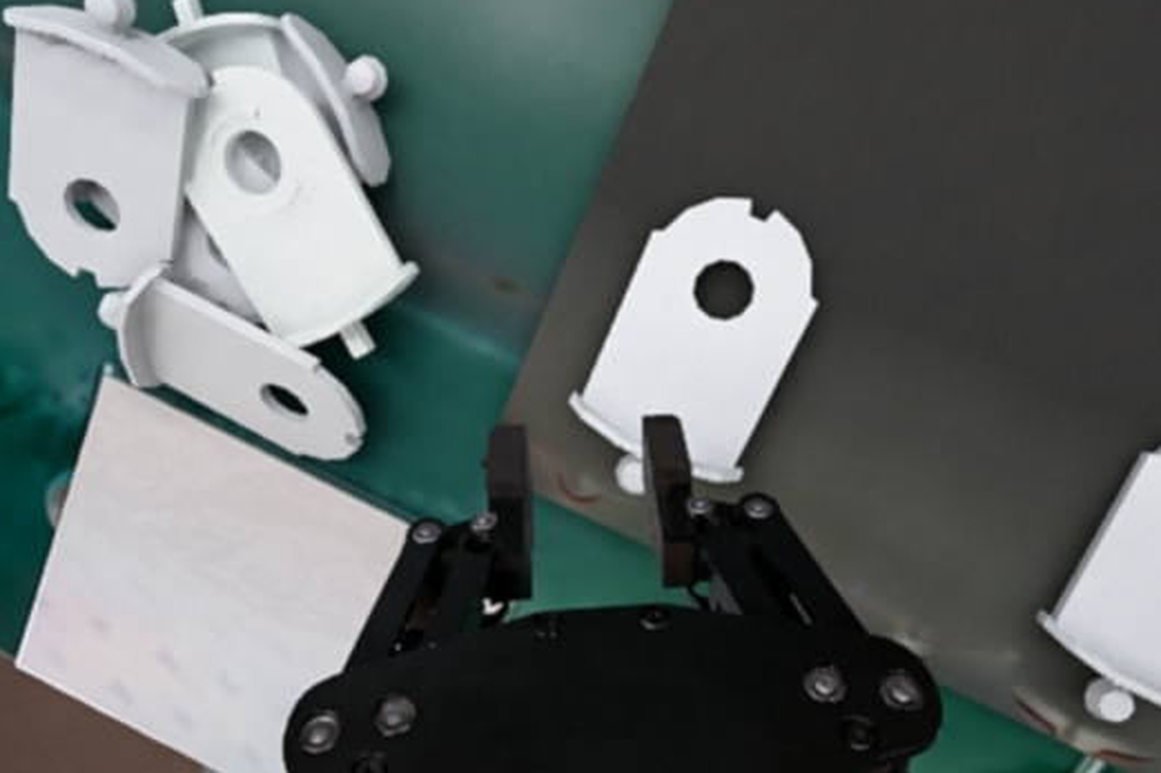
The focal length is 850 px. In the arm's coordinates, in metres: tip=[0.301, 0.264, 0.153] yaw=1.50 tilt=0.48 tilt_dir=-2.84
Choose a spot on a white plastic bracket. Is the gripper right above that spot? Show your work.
White plastic bracket: pixel (177, 335)
Where the gripper would land: (630, 377)
Offset right in the image ≈ -0.151 m
Offset up in the image ≈ 0.022 m
Image right, in the arm's axes = (cos(yaw), sin(yaw)) = (cos(1.50), sin(1.50)) = (0.071, 0.997)
Image up, in the arm's axes = (-sin(yaw), cos(yaw)) = (-0.997, 0.071)
Move = offset right × image right + offset up × image up = -0.151 × (0.071, 0.997) + 0.022 × (-0.997, 0.071) = (-0.033, -0.149) m
New position = tip + move = (0.301, 0.264) + (-0.033, -0.149) = (0.268, 0.115) m
Distance to move = √((-0.033)² + (-0.149)²) = 0.153 m
Lined up (within 0.02 m)? 0.153 ≥ 0.02, so no
